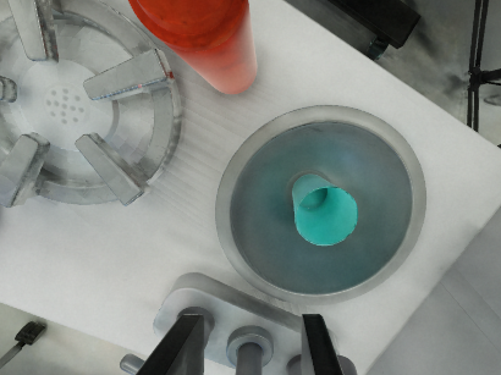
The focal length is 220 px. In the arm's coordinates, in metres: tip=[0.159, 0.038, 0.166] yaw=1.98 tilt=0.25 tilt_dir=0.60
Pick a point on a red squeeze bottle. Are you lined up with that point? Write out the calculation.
Red squeeze bottle: pixel (235, 66)
Spot straight below the gripper: (261, 196)
Gap right in the picture ≈ -0.007 m
Gap up in the picture ≈ 0.094 m
Picture right, in the arm's axes = (cos(yaw), sin(yaw)) = (cos(1.98), sin(1.98)) = (-0.398, 0.917)
Picture up, in the arm's axes = (-sin(yaw), cos(yaw)) = (-0.917, -0.398)
Move = gap right × picture right + gap up × picture up = -0.007 × (-0.398, 0.917) + 0.094 × (-0.917, -0.398) = (-0.083, -0.044) m
New position = tip + move = (0.159, 0.038) + (-0.083, -0.044) = (0.076, -0.006) m
Length of the move = √((-0.083)² + (-0.044)²) = 0.094 m
Lined up (within 0.02 m)? 0.094 ≥ 0.02, so no
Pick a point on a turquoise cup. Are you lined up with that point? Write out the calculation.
Turquoise cup: pixel (325, 221)
Spot straight below the gripper: (261, 196)
Gap right in the picture ≈ 0.059 m
Gap up in the picture ≈ -0.018 m
Picture right, in the arm's axes = (cos(yaw), sin(yaw)) = (cos(1.98), sin(1.98)) = (-0.398, 0.917)
Picture up, in the arm's axes = (-sin(yaw), cos(yaw)) = (-0.917, -0.398)
Move = gap right × picture right + gap up × picture up = 0.059 × (-0.398, 0.917) + (-0.018) × (-0.917, -0.398) = (-0.007, 0.061) m
New position = tip + move = (0.159, 0.038) + (-0.007, 0.061) = (0.152, 0.099) m
Length of the move = √((-0.007)² + 0.061²) = 0.061 m
Lined up (within 0.02 m)? 0.061 ≥ 0.02, so no
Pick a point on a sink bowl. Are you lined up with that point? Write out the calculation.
Sink bowl: pixel (397, 193)
Spot straight below the gripper: (261, 196)
Gap right in the picture ≈ 0.116 m
Gap up in the picture ≈ 0.012 m
Picture right, in the arm's axes = (cos(yaw), sin(yaw)) = (cos(1.98), sin(1.98)) = (-0.398, 0.917)
Picture up, in the arm's axes = (-sin(yaw), cos(yaw)) = (-0.917, -0.398)
Move = gap right × picture right + gap up × picture up = 0.116 × (-0.398, 0.917) + 0.012 × (-0.917, -0.398) = (-0.057, 0.102) m
New position = tip + move = (0.159, 0.038) + (-0.057, 0.102) = (0.102, 0.140) m
Length of the move = √((-0.057)² + 0.102²) = 0.117 m
Lined up (within 0.02 m)? 0.117 ≥ 0.02, so no
